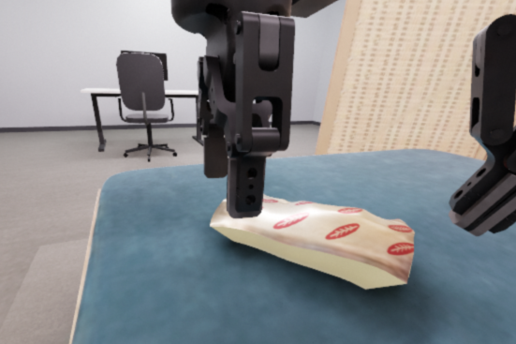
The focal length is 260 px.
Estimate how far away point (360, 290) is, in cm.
17.5
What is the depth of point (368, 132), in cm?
72.0
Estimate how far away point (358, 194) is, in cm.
33.1
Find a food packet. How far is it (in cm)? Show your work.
Position in the image: (310, 242)
Edge pixels: (217, 207), (411, 262)
Span in pixels = sqrt((411 - 217)^2 + (262 - 207)^2) = 202 px
Real span: about 14.6 cm
Distance = focal length * real span / span in pixels = 260 * 14.6 / 202 = 18.8 cm
